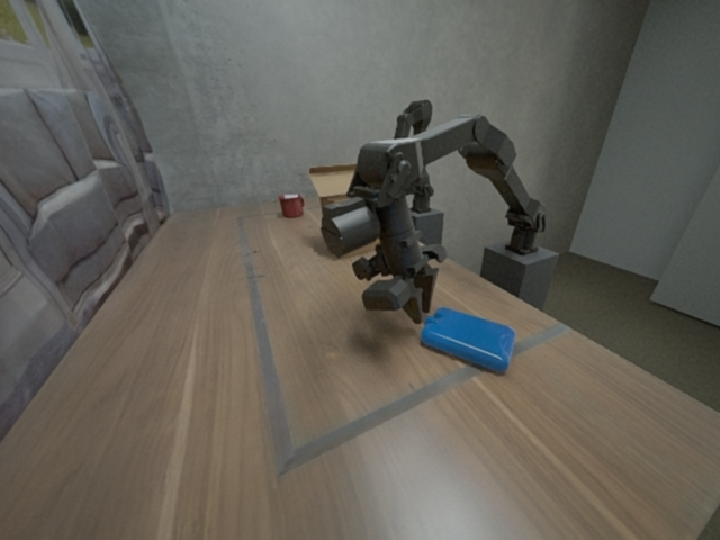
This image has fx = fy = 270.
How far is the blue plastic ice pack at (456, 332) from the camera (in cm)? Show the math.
True span ≈ 13.4 cm
Edges: (425, 322), (511, 351)
Span in pixels = √((511 − 425)² + (351 − 322)²) = 91 px
Depth = focal length × true span ÷ span in pixels = 270 × 13.4 ÷ 91 = 39.8 cm
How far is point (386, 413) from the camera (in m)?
0.319
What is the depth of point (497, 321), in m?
0.472
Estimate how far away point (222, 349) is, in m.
0.416
